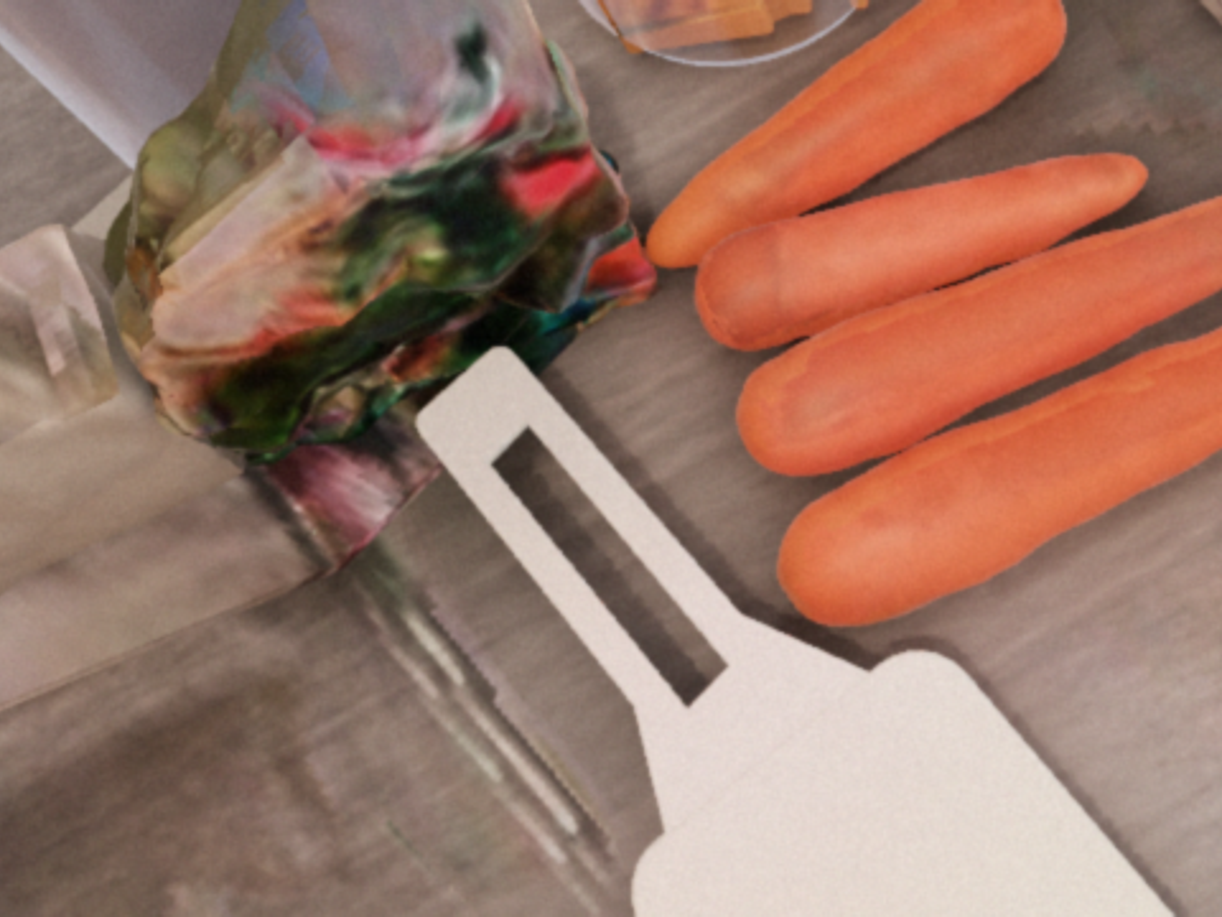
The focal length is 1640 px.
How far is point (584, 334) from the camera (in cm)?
52.7
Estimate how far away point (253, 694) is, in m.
0.503
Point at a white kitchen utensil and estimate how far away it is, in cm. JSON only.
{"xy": [897, 785], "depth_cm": 41.8}
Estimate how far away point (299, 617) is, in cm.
50.9
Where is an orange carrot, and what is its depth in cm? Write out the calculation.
Position in the image: (922, 82)
Endpoints: (818, 79), (883, 168)
Span in pixels = √((883 − 818)² + (168 − 79)²) = 110 px
Real span ≈ 3.4 cm
Distance = focal length × real span ÷ span in pixels = 1640 × 3.4 ÷ 110 = 50.7 cm
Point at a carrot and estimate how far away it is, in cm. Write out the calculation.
Position in the image: (973, 347)
Endpoints: (1009, 265), (1060, 371)
Span in pixels = √((1060 − 1009)² + (371 − 265)²) = 118 px
Real span ≈ 3.5 cm
Distance = focal length × real span ÷ span in pixels = 1640 × 3.5 ÷ 118 = 48.6 cm
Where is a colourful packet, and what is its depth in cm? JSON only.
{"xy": [332, 149], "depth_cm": 38.4}
